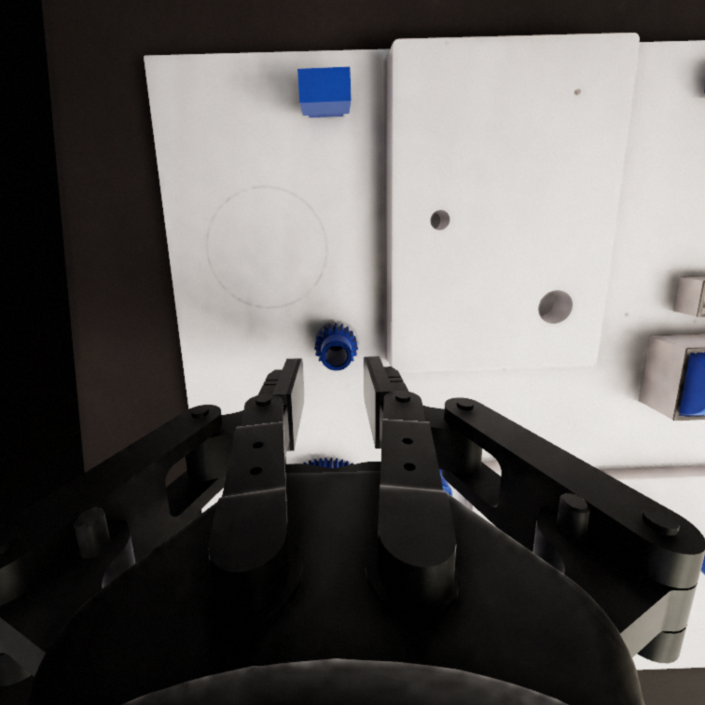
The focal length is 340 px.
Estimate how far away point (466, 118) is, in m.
0.15
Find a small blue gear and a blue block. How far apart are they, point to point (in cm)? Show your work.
Small blue gear: pixel (350, 339), depth ≈ 17.5 cm
Blue block: pixel (317, 86), depth ≈ 13.7 cm
Offset across the image ≈ 10.6 cm
Depth offset = 17.5 - 13.7 = 3.8 cm
Total distance = √(offset across the image² + depth offset²) = √(10.6² + 3.8²) = 11.3 cm
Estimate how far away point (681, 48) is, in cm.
15.9
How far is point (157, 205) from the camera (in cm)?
17.7
